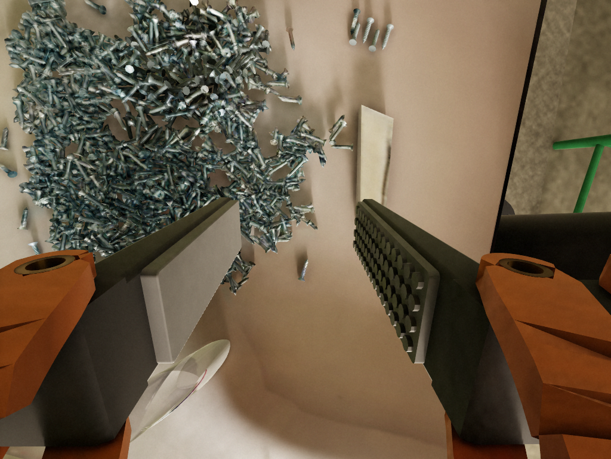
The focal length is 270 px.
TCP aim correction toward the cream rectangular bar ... 6 centimetres to the right / 1 centimetre up.
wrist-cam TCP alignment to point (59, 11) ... 20 centimetres to the left / 14 centimetres up.
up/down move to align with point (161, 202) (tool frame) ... It's 2 centimetres down.
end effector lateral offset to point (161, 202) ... 12 centimetres to the left.
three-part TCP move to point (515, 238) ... 22 centimetres to the right / 6 centimetres down / 14 centimetres forward.
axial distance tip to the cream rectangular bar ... 13 centimetres.
